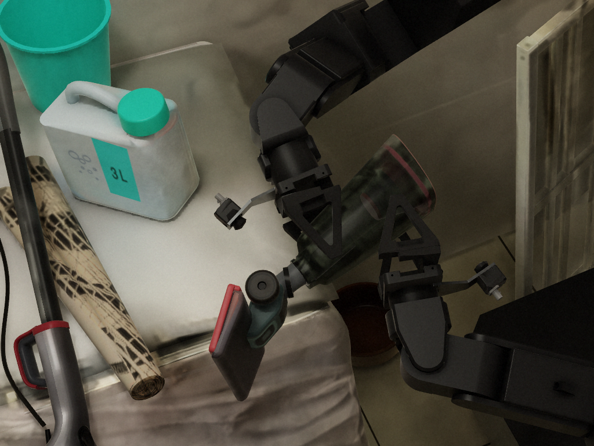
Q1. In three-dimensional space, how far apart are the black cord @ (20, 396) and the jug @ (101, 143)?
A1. 1.1 feet

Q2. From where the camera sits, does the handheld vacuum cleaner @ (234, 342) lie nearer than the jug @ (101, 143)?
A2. yes

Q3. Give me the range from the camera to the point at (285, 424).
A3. 5.1 feet

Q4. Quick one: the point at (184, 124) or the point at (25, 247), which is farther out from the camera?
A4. the point at (184, 124)

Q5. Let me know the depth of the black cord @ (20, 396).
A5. 4.6 feet

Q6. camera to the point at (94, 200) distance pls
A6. 5.2 feet

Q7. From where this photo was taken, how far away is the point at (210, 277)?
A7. 5.0 feet

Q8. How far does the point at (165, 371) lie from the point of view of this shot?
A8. 4.8 feet

